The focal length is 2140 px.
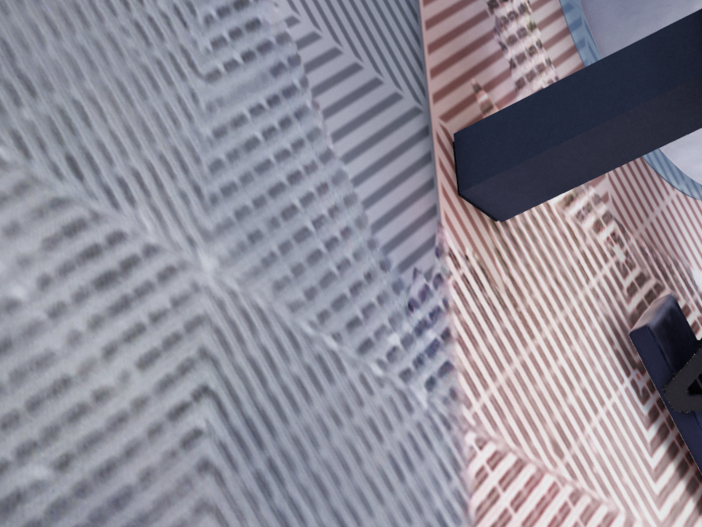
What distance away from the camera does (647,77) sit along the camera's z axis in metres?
1.171

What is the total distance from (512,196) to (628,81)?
10.2 cm

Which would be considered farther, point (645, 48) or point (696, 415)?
point (696, 415)

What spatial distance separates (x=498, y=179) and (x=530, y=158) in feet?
0.084

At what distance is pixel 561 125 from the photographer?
3.932 ft

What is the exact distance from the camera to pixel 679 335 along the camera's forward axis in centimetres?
133.0

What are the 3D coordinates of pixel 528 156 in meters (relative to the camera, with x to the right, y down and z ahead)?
(0.100, -0.060, 1.205)

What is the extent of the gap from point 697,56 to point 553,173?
0.369ft

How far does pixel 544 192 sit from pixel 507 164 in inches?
1.34

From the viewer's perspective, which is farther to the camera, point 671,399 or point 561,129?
point 671,399

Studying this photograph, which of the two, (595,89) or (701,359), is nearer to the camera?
(595,89)

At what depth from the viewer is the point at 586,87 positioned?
119.7cm

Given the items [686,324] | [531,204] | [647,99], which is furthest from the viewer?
[686,324]

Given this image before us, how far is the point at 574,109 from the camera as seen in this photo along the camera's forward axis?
1.197 metres

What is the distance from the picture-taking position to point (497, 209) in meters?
1.245

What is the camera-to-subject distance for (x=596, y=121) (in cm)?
118.3

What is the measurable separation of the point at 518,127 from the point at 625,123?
0.068 metres

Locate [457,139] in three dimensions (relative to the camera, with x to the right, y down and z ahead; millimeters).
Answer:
(62, -72, 1246)

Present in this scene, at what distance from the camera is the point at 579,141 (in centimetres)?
119.3

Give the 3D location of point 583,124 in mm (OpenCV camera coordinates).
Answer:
(129, -77, 1188)

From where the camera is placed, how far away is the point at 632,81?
46.36 inches

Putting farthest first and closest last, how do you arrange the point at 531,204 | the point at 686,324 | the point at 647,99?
the point at 686,324 > the point at 531,204 > the point at 647,99

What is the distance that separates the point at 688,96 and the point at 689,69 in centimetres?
1.6
